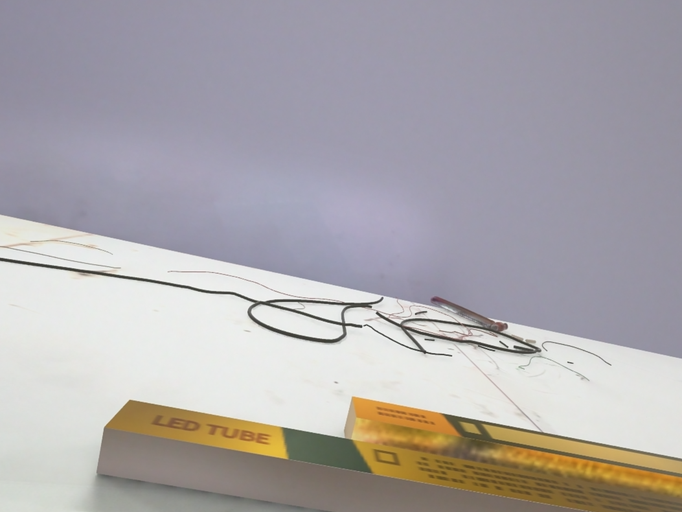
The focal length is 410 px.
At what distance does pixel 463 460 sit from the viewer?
416 millimetres

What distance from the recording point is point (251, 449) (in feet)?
1.162

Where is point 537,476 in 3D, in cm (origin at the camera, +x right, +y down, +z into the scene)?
(19.9, 22.4, 41.8)

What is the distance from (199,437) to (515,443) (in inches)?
13.69

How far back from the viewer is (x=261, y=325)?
809 mm

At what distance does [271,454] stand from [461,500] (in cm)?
17.5

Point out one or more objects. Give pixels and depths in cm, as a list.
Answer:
- looped black cable (275, 330): 79.4 cm
- thick black cable (416, 331): 102.1 cm
- reddish-brown hammer (440, 302): 144.4 cm
- long black cable (47, 266): 87.2 cm

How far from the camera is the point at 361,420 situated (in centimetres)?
44.7

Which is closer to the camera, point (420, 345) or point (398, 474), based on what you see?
point (398, 474)

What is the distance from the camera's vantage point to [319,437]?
1.303ft

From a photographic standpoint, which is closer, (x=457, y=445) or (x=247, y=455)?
(x=247, y=455)

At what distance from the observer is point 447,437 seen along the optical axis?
45.7 cm

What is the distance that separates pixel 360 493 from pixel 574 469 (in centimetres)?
27.6

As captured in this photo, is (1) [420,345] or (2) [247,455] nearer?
(2) [247,455]

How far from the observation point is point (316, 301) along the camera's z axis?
109.0 cm

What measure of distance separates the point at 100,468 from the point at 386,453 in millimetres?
252

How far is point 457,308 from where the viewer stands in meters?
1.382

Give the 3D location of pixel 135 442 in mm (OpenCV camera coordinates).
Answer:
(-172, 157, 341)
